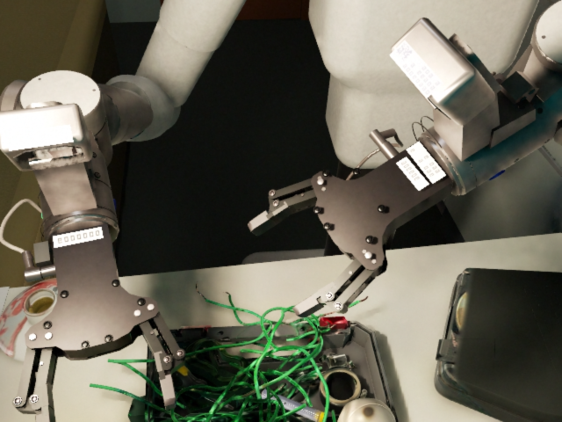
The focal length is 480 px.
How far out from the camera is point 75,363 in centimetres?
62.9

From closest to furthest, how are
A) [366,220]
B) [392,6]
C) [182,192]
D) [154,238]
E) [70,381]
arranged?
1. [366,220]
2. [392,6]
3. [70,381]
4. [154,238]
5. [182,192]

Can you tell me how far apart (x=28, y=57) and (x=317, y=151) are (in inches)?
47.37

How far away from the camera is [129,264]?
1677 mm

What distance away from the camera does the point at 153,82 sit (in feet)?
2.208

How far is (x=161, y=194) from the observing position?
1.932 meters

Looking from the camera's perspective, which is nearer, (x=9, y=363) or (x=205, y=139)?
(x=9, y=363)

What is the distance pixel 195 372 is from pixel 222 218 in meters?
1.284

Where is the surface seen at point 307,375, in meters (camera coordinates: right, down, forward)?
(0.034, 0.210, 0.611)

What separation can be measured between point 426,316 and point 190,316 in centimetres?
34.4

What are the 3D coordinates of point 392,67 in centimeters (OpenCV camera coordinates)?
(13.8, -17.7, 59.0)

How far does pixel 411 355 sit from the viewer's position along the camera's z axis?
0.656 m

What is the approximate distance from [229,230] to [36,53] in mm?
853

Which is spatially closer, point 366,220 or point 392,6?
point 366,220

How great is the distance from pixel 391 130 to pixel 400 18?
22.5 centimetres

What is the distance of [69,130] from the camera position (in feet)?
0.909

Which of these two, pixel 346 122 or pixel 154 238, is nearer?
pixel 346 122

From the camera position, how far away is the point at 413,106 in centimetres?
65.9

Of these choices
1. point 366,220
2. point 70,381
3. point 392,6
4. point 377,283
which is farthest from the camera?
point 377,283

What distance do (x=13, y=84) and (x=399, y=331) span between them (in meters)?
0.559

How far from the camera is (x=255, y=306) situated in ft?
2.304

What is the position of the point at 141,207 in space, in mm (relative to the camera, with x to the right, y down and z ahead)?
(-546, -16, 1878)

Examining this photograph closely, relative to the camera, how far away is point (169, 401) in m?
0.324
